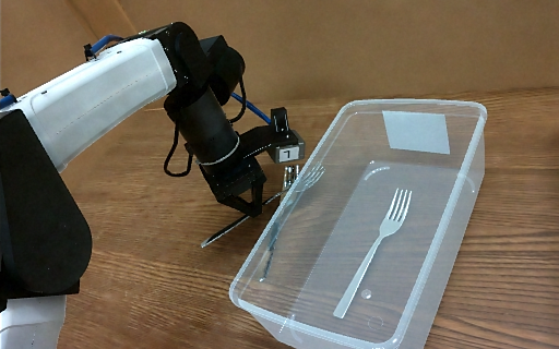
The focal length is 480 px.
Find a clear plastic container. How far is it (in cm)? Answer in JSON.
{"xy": [390, 307], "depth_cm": 51.6}
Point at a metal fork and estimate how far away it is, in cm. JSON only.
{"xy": [211, 239], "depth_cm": 66.2}
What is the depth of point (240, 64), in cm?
60.1
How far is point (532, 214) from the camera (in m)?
0.53
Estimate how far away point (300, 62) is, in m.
0.82
